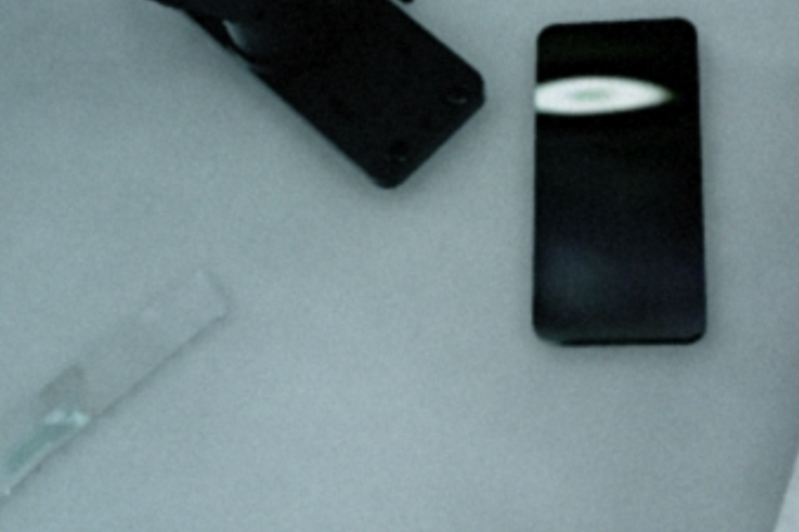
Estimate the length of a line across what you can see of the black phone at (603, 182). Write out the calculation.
True size: about 7.4 cm
Endpoints: (534, 182), (702, 182)
Size in the image = 702 - 534 = 168 px
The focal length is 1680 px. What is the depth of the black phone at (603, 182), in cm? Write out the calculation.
Depth = focal length * true size / size in the image = 1680 * 7.4 / 168 = 74.0 cm
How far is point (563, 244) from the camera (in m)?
0.730
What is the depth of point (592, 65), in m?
0.766
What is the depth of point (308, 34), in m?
0.760
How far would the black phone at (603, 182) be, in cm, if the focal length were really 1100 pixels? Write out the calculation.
Depth = focal length * true size / size in the image = 1100 * 7.4 / 168 = 48.5 cm
